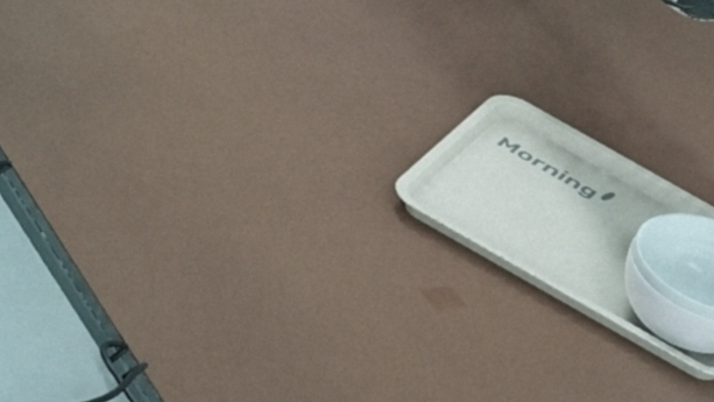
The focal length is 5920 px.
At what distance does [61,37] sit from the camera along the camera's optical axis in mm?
4526

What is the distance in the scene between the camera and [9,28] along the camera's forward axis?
4514mm

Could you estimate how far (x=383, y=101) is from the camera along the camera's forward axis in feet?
15.09

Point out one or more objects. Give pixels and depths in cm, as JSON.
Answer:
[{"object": "white round container", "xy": [704, 295], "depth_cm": 448.2}]

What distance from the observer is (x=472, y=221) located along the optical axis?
4492mm

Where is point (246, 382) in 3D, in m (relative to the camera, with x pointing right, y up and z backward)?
(-0.079, -0.130, -4.235)

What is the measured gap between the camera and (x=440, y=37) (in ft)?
15.43

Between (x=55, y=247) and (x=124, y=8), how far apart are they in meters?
0.30

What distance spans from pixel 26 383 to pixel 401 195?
423mm

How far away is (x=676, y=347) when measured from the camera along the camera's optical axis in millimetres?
4441

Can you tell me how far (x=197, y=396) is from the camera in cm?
420.3

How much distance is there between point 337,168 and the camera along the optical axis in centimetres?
450.1

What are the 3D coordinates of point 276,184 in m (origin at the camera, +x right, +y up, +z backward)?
(-0.060, 0.012, -4.456)

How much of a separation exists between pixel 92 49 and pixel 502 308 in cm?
38.3

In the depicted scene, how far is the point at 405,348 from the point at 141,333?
0.21m
